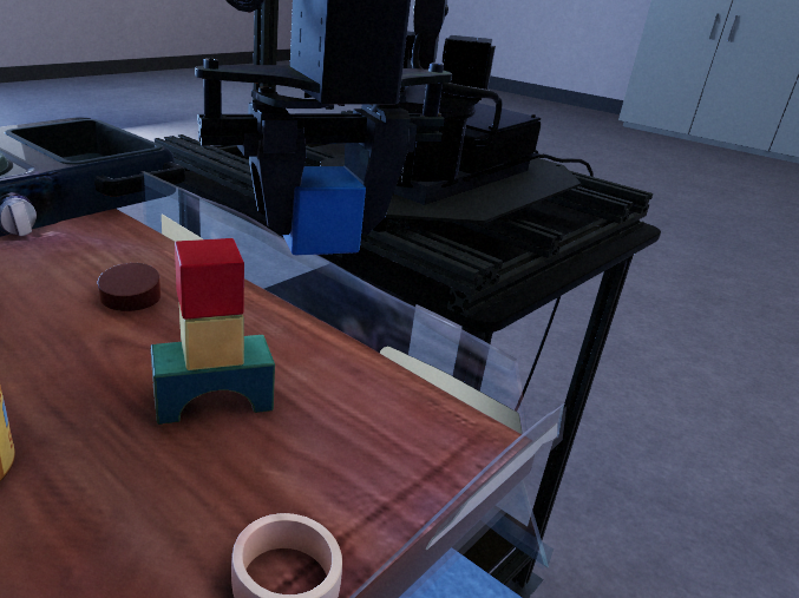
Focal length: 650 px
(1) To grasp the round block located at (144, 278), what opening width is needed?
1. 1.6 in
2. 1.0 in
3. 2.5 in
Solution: 1
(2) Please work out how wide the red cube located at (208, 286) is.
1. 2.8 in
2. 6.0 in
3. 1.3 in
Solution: 3
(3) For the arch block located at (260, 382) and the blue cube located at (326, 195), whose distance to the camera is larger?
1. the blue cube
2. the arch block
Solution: 2
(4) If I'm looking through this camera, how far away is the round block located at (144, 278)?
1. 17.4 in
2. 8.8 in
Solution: 1
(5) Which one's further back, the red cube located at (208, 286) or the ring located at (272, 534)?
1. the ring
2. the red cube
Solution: 2
